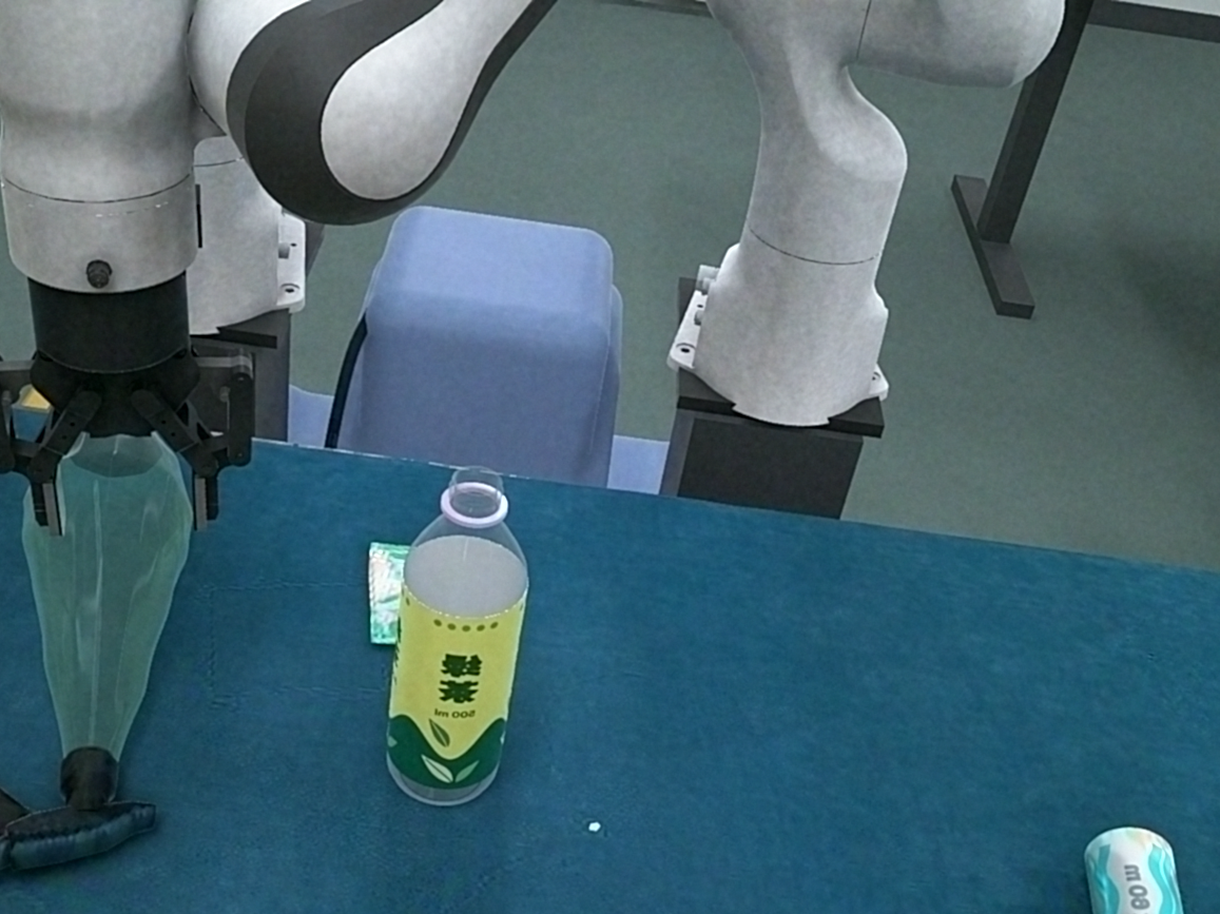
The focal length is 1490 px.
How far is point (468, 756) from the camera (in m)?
0.829
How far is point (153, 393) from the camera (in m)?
0.757
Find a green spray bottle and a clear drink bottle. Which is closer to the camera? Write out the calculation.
Green spray bottle: pixel (143, 532), depth ≈ 90.4 cm
Clear drink bottle: pixel (452, 644), depth ≈ 77.4 cm
Compare the depths: 77.4 < 90.4
Closer to the camera: clear drink bottle
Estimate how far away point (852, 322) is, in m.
1.185
